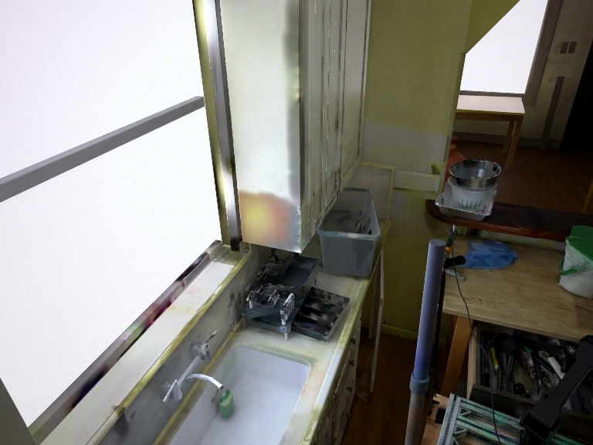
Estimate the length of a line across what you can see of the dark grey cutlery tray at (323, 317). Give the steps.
Real size ≈ 16.2 cm
Edge pixels: (303, 305), (337, 323)
Size in pixels = sqrt((337 - 303)^2 + (323 - 305)^2) = 38 px
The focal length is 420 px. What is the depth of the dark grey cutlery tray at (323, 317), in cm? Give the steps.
Depth = focal length * real size / size in pixels = 420 * 16.2 / 38 = 179.1 cm
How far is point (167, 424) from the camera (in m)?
1.324
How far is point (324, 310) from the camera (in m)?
1.778
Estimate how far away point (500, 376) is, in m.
1.649
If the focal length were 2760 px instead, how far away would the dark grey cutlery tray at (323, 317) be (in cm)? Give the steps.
Depth = focal length * real size / size in pixels = 2760 * 16.2 / 38 = 1176.6 cm
